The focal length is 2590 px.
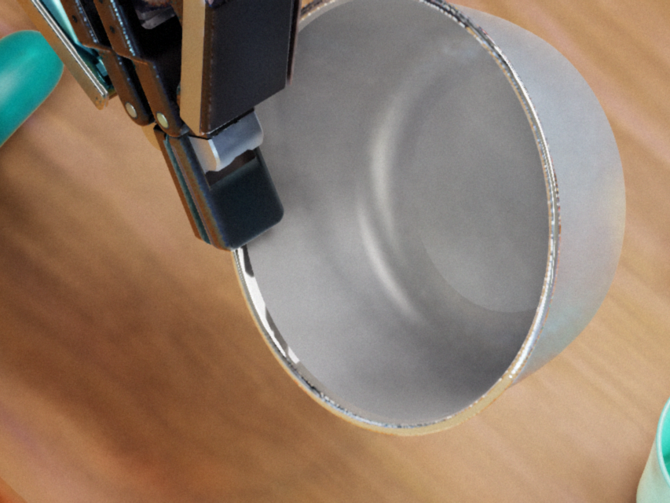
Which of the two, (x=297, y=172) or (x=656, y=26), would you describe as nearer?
(x=297, y=172)

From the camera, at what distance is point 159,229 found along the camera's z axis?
0.822 m

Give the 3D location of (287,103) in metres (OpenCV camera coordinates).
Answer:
(-0.013, -0.041, 0.719)

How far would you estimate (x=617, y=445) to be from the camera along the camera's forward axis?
80.8cm

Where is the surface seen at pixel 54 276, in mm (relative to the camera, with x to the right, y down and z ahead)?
(-88, 8, 814)

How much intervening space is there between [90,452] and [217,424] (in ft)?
0.132

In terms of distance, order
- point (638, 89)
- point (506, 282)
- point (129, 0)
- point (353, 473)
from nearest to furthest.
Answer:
point (129, 0) → point (506, 282) → point (353, 473) → point (638, 89)

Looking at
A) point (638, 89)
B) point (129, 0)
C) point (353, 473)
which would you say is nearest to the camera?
point (129, 0)

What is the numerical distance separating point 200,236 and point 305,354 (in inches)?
1.74

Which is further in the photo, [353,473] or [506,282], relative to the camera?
[353,473]

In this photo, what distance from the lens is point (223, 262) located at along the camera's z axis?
0.819m

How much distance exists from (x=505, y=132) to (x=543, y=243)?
1.27 inches

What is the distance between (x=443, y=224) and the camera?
2.389 ft

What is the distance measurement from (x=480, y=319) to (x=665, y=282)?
124 millimetres

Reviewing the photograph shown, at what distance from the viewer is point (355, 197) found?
74.1 centimetres

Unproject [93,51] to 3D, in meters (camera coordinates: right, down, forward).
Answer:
(-0.067, -0.055, 0.715)

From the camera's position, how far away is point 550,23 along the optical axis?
0.857 metres

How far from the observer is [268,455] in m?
0.798

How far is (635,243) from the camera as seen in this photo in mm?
832

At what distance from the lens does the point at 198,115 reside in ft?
2.197

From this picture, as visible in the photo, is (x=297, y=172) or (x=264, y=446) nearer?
(x=297, y=172)

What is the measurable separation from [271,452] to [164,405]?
0.036 metres

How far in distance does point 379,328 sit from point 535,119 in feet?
0.370
